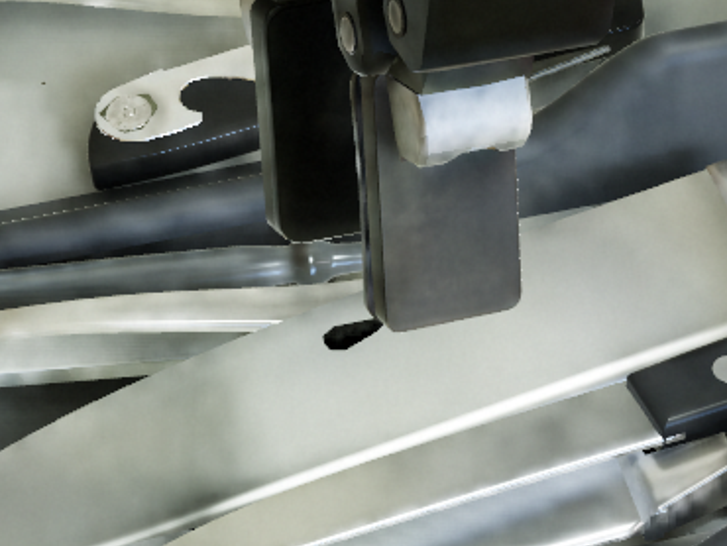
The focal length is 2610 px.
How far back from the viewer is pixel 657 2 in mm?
569

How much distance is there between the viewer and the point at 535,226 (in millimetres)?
535

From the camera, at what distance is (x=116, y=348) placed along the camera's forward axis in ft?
1.67

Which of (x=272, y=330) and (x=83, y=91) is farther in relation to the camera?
(x=83, y=91)

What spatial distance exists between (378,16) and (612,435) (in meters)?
0.16

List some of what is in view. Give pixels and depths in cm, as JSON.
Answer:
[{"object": "corkscrew", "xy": [181, 130], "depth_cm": 54.1}, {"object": "knife", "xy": [248, 537], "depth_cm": 46.7}]

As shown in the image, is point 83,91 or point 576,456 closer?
point 576,456

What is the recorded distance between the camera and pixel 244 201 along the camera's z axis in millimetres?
530

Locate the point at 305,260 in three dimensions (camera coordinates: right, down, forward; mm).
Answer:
(-11, -3, 518)

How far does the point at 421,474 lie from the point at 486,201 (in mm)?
123

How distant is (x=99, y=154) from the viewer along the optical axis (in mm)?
539

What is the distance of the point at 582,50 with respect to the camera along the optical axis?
1.820 ft

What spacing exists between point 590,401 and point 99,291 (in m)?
0.10

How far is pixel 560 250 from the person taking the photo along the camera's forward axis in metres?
0.51

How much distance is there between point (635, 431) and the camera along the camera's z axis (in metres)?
0.48

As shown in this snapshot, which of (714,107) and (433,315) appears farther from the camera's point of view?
(714,107)

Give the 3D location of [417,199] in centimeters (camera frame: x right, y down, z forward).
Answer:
(0.7, -1.0, 36.0)

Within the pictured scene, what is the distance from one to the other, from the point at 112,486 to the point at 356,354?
0.05 m
